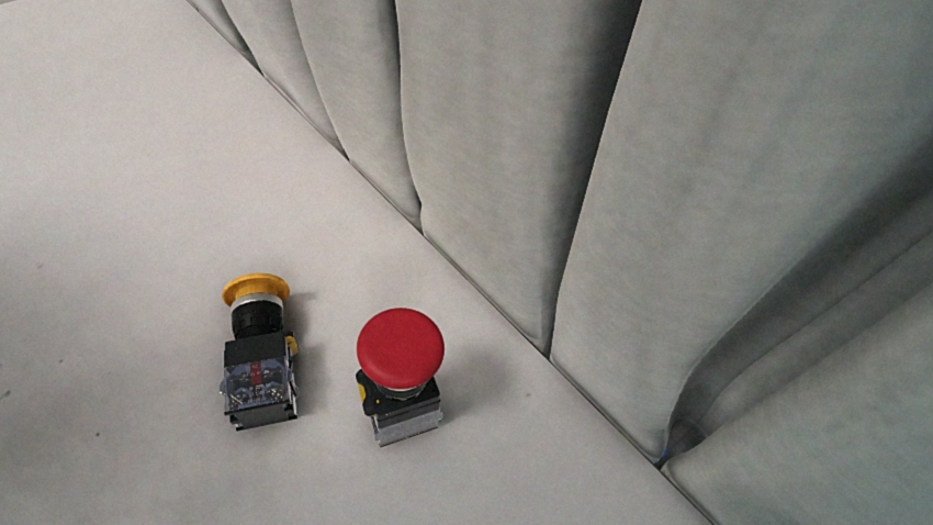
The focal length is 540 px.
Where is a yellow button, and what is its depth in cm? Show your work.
Location: (248, 376)
Edges: (259, 272), (259, 425)
Apparent size = 425 - 272 = 153 px
True size ≈ 8.0 cm
Distance = focal length × true size / apparent size = 540 × 8.0 / 153 = 28.2 cm
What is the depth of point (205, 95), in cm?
48.3
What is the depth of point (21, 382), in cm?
29.9
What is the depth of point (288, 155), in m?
0.427
